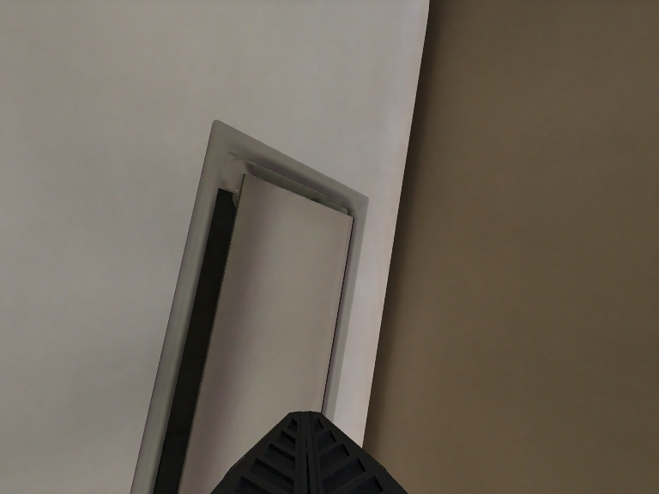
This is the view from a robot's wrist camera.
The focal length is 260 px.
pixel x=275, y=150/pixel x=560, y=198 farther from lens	Pixel x=560, y=198
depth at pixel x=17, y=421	8.4cm
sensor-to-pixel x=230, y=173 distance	14.5cm
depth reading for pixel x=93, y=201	9.8cm
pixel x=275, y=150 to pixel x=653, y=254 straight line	23.4cm
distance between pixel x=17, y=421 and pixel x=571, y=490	29.6cm
